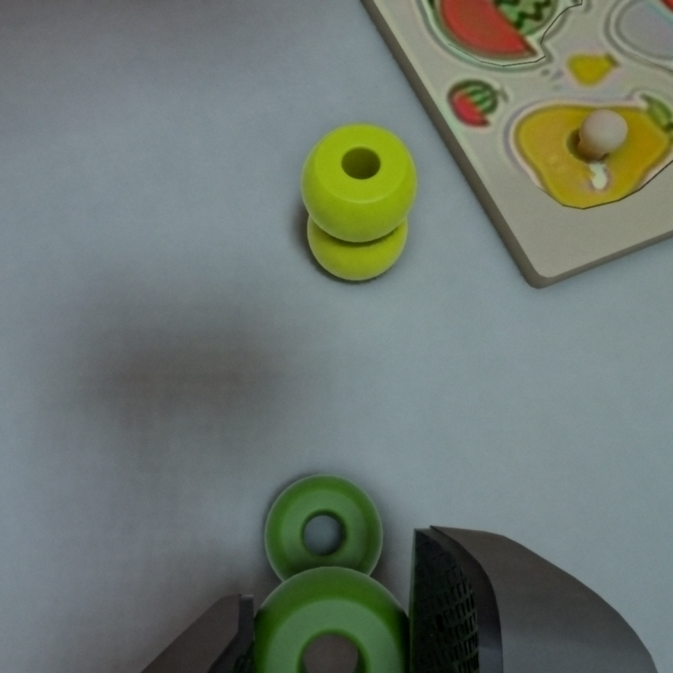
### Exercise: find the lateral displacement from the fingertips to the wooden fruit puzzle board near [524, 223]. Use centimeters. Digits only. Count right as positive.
+6

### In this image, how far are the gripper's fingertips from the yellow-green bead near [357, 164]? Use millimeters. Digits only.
115

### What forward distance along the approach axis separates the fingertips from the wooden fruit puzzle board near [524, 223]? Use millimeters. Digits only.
86

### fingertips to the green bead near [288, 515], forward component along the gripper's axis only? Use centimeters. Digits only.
3

